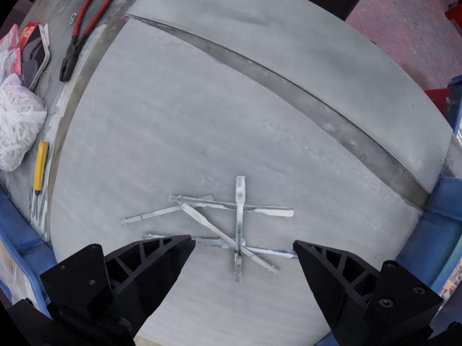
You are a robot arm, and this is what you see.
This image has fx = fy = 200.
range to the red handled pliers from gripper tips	10.8 inches
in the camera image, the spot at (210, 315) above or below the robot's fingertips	below
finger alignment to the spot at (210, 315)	1.5 inches to the left, then 4.5 inches down
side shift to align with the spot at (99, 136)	5.8 inches to the left
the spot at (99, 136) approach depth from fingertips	1.6 inches
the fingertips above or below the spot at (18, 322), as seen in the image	above
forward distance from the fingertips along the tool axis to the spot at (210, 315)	1.5 inches
